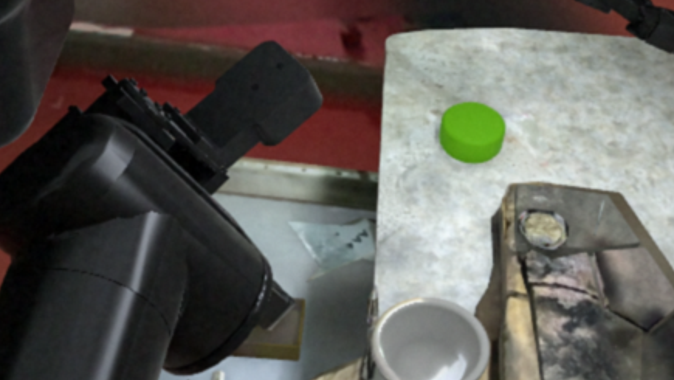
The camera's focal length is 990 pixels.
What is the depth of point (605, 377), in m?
0.739
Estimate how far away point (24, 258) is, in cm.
41.7
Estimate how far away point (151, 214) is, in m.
0.437
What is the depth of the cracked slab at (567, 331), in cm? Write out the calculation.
True span: about 7.6 cm
Edges: (534, 337), (627, 321)
Span in the image = sqrt((627 - 534)^2 + (337 - 321)^2) = 94 px
Distance = focal length * true span / span in the image = 990 * 7.6 / 94 = 80.0 cm
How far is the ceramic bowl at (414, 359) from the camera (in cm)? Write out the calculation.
True span: about 8.8 cm
Edges: (372, 349), (489, 349)
Span in the image = 489 - 372 = 117 px
Distance = focal length * true span / span in the image = 990 * 8.8 / 117 = 74.5 cm
